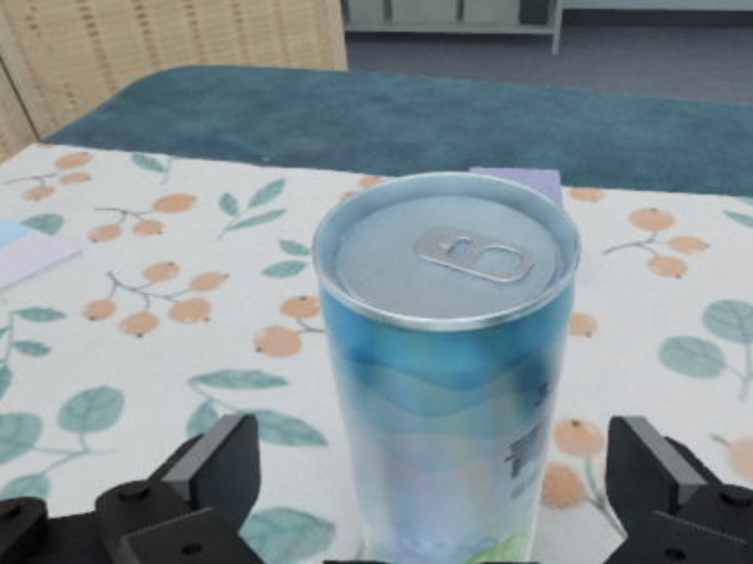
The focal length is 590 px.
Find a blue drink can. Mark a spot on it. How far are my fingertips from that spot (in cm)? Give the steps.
Where the fingertips would meet: pixel (432, 443), depth ≈ 15.1 cm
Blue drink can: pixel (423, 442), depth ≈ 12.4 cm
Ahead = object depth − fingertip depth = 12.4 − 15.1 = -2.7 cm
Right of the fingertips ≈ -0.2 cm
Down from the fingertips ≈ -0.5 cm
Distance = √(ahead² + right² + down²) = √((-2.7)² + (-0.2)² + (-0.5)²) = 2.8 cm
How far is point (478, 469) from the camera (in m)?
0.131
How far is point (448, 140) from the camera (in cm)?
49.7
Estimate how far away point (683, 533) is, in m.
0.080
